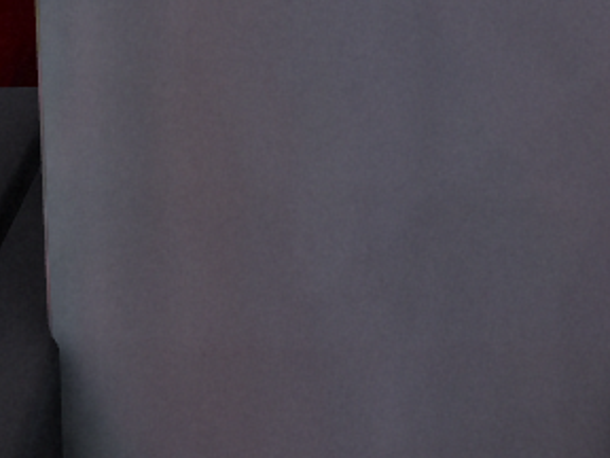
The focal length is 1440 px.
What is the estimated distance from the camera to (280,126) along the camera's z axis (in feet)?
0.131

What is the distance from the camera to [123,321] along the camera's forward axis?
0.133ft

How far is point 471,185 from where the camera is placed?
3.9 cm

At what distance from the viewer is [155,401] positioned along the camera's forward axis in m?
0.041

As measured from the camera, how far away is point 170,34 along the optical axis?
40mm

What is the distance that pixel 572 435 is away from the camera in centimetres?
4.0

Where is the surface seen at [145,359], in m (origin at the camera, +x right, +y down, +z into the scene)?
(-0.005, 0.004, 0.041)

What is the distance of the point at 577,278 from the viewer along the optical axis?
3.9cm

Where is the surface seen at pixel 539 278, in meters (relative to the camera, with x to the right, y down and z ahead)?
(0.006, 0.001, 0.039)

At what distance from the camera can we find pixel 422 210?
0.130ft

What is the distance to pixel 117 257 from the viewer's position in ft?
0.133

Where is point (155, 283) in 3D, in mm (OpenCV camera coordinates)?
(-4, 2, 40)
